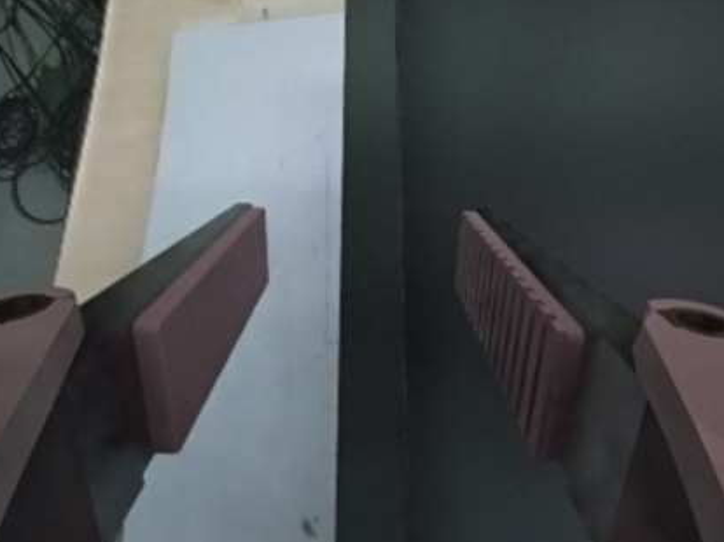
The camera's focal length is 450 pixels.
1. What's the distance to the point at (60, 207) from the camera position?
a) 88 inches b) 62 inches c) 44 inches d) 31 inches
c) 44 inches
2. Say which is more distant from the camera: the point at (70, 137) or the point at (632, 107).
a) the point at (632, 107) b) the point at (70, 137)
b) the point at (70, 137)
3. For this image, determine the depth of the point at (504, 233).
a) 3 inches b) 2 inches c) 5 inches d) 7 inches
a) 3 inches
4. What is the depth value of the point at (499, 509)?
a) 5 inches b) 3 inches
a) 5 inches
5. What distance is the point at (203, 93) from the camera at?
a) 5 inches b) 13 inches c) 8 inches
b) 13 inches
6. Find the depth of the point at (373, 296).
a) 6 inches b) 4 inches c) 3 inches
b) 4 inches
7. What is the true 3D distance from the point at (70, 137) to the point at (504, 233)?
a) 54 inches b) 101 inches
a) 54 inches
